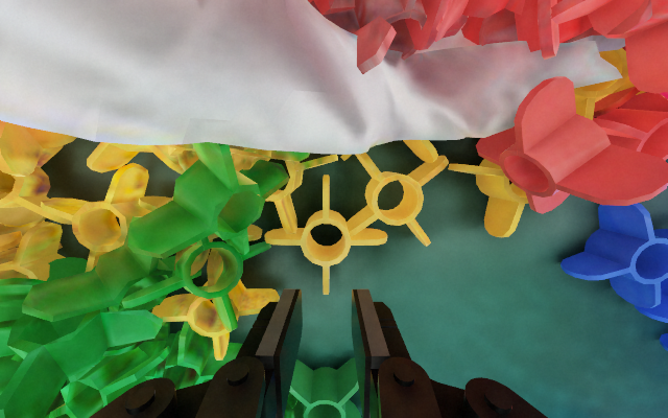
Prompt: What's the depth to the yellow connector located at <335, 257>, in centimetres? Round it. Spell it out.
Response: eleven centimetres

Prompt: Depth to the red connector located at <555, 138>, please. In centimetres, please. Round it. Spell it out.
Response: eight centimetres

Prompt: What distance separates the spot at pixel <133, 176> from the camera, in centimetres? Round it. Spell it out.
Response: eleven centimetres

